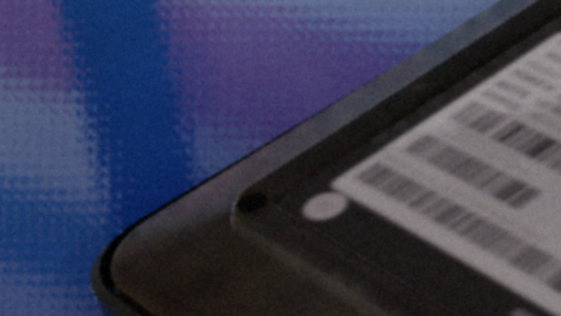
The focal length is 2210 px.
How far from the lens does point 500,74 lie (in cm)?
34.4

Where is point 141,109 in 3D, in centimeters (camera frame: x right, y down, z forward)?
(-2.6, -0.9, 40.9)

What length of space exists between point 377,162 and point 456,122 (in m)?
0.014

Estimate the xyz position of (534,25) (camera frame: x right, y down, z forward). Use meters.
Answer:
(0.040, -0.021, 0.352)

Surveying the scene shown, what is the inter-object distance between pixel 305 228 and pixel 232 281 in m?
0.013

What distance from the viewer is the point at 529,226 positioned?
311 millimetres

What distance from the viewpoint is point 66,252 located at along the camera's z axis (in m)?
0.377

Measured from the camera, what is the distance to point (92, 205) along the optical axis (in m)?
0.387

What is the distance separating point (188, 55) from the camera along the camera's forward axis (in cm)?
42.1

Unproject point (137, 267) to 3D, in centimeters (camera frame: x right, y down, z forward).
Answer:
(-2.2, 1.7, 33.7)

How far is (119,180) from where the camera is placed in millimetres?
391

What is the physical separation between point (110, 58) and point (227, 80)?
0.029 meters

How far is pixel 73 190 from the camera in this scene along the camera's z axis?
0.393 m

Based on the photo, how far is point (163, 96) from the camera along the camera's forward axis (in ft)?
1.348

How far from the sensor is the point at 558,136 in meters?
0.327

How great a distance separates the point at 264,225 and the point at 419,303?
34 millimetres

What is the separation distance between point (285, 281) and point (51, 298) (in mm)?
63
